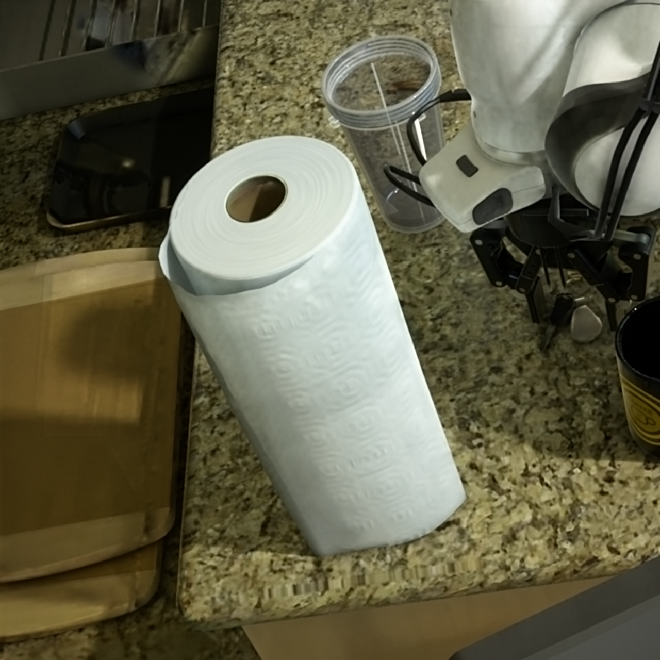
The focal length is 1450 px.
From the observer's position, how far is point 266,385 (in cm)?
96.7

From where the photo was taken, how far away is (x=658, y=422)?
1042 millimetres

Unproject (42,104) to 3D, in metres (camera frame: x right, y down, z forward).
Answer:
(-0.346, -0.271, 1.752)

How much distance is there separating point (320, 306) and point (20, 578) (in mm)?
498

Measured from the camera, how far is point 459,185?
1.02m

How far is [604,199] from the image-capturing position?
34.33 inches

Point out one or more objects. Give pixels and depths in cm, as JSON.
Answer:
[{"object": "white paper towel roll", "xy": [299, 211], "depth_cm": 94.2}, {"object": "wooden cutting board", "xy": [131, 585], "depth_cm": 125.5}]

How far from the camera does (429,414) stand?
1.05m

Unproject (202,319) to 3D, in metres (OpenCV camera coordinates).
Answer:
(-0.082, -0.006, 0.937)

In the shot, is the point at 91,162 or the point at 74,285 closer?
the point at 74,285

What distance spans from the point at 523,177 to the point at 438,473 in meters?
0.23

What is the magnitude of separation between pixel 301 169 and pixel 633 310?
27.0 cm

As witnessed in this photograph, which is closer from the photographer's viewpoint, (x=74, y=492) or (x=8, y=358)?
(x=74, y=492)

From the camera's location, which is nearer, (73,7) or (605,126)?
(605,126)

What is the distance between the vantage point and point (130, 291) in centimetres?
146.8

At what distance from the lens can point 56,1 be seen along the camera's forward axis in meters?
1.89

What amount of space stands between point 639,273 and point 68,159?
0.81 meters

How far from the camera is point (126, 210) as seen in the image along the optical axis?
159.8 centimetres
